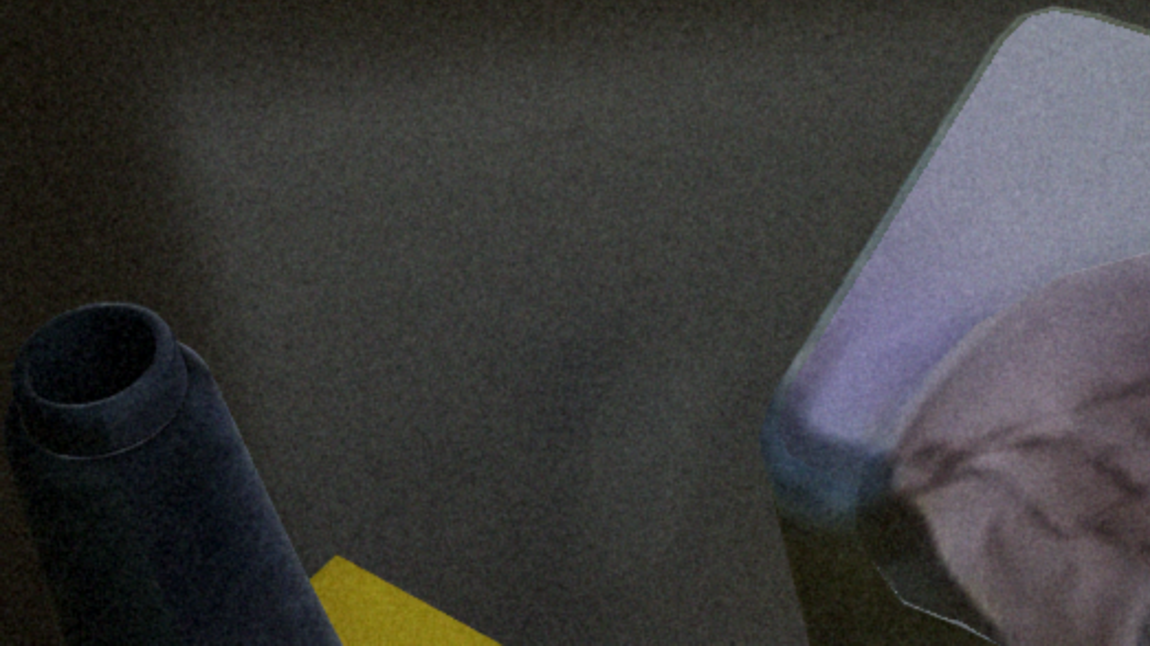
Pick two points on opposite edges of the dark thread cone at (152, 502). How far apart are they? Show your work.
True span: about 5.1 cm
Edge pixels: (35, 559), (250, 456)
Span in pixels = sqrt((250 - 35)^2 + (559 - 456)^2) = 238 px
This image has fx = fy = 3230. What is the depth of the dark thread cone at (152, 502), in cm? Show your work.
Depth = focal length * true span / span in pixels = 3230 * 5.1 / 238 = 69.2 cm
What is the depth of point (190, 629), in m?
0.70
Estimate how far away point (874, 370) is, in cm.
89.6
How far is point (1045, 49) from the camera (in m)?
0.99
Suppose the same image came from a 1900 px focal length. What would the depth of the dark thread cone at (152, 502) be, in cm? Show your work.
Depth = focal length * true span / span in pixels = 1900 * 5.1 / 238 = 40.7 cm
